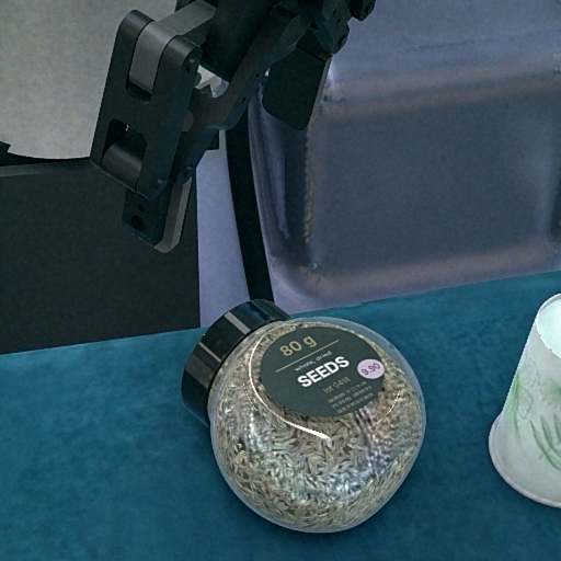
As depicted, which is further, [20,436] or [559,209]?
[559,209]

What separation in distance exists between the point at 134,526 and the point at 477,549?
0.502ft

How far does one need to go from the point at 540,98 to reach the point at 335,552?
0.393 meters

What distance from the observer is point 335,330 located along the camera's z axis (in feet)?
2.048

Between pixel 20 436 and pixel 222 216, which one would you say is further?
pixel 222 216

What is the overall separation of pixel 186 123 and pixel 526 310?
0.235m

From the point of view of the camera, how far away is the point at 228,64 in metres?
0.460

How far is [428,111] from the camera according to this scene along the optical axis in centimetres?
88.1

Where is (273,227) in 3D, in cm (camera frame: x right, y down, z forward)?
(-0.5, -3.6, 95.8)

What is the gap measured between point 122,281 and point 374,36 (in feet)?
0.723

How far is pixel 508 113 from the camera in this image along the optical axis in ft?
2.948

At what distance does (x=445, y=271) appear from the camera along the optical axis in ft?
3.200

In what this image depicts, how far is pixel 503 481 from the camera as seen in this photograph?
649 mm

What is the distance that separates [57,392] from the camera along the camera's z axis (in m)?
0.686

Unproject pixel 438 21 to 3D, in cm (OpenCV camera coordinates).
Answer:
(10.1, -16.5, 89.0)

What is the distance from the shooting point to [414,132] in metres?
0.889

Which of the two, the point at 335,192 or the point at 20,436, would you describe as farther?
the point at 335,192
